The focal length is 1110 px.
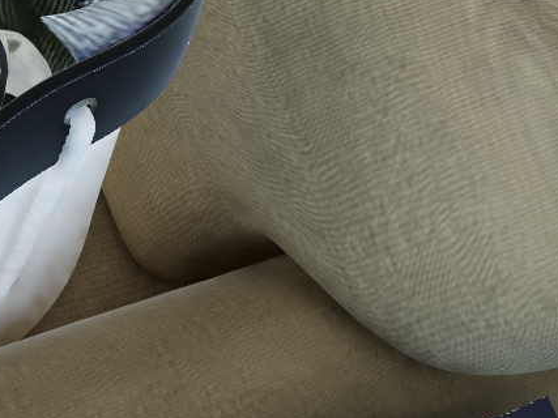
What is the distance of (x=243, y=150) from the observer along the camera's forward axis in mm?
849

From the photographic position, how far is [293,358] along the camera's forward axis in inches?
32.62

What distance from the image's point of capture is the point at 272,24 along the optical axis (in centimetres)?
82.7

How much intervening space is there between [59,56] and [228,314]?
10.27 inches

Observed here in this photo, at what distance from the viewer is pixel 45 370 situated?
2.594 feet

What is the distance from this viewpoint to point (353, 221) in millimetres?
803

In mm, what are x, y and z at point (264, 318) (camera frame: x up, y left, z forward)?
(-83, 11, 846)

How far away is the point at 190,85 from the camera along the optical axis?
0.88m

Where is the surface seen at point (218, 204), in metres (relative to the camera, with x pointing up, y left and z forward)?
(0.004, 0.048, 0.890)

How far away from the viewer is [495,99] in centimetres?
76.6

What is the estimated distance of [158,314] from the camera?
0.85 m

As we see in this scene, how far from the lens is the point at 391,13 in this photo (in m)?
0.79

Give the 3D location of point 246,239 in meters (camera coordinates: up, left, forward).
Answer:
(-0.025, 0.027, 0.927)
